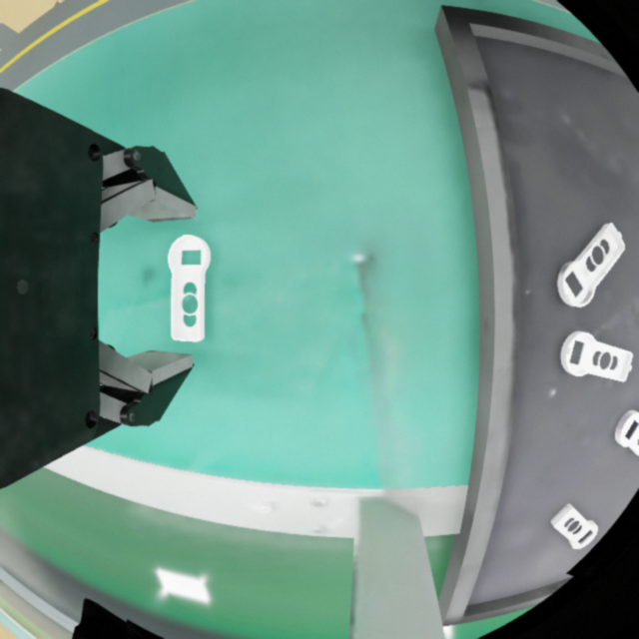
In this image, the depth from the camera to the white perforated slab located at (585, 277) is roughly 14 centimeters.
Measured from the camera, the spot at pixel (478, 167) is 14 centimeters away.
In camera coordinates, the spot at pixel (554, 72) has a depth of 13 centimeters.
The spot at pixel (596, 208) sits 13 centimeters from the camera.
